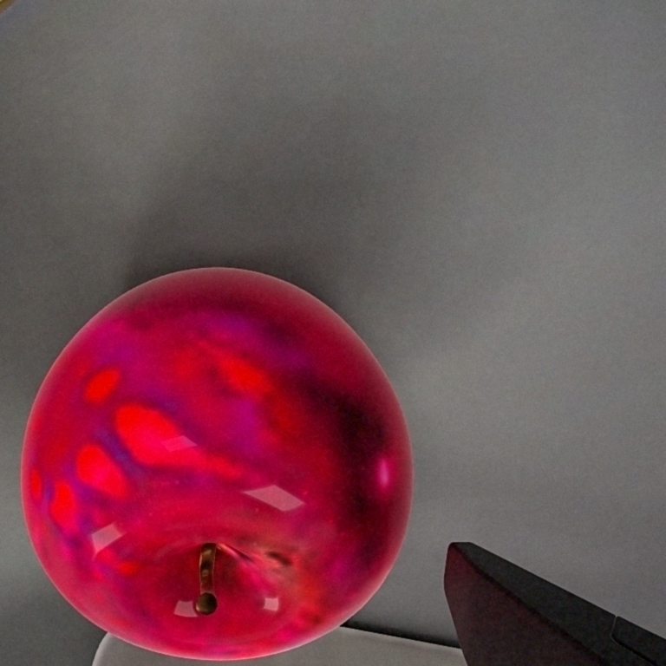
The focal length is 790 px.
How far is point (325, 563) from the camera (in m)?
0.14
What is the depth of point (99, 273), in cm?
18.9
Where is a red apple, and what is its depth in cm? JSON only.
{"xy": [203, 440], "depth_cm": 13.1}
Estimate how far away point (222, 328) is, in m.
0.14
